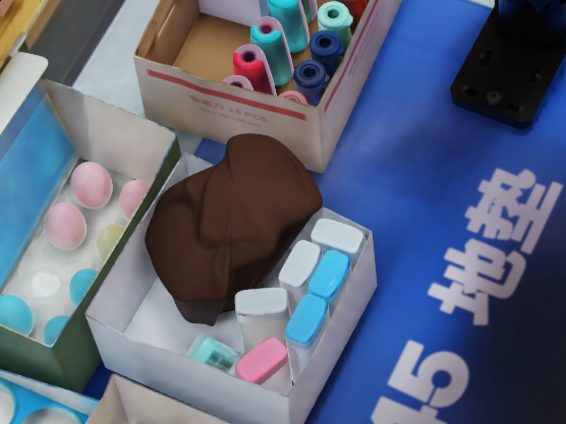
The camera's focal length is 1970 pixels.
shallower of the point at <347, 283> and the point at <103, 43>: the point at <347, 283>
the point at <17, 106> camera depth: 1.36 metres
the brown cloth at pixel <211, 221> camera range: 1.39 metres
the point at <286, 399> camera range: 1.34 metres
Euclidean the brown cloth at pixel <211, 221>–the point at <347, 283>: 0.11 metres
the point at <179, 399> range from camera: 1.43 metres
